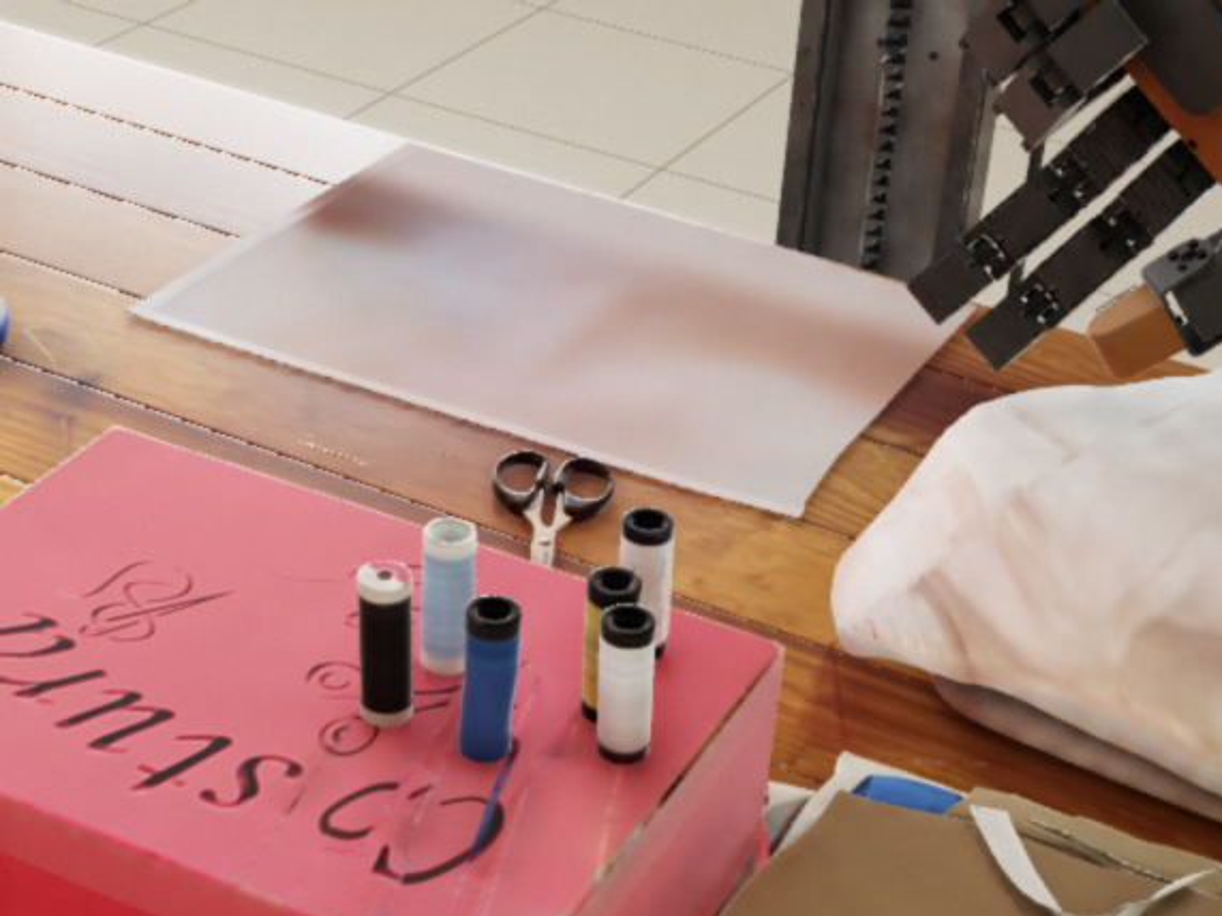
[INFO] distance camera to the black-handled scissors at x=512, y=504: 1.138 metres
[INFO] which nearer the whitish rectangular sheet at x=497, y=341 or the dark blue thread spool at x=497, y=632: The dark blue thread spool
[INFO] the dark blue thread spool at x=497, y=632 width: 0.018 metres
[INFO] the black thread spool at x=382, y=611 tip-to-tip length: 0.060 metres
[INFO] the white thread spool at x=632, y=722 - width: 0.018 metres
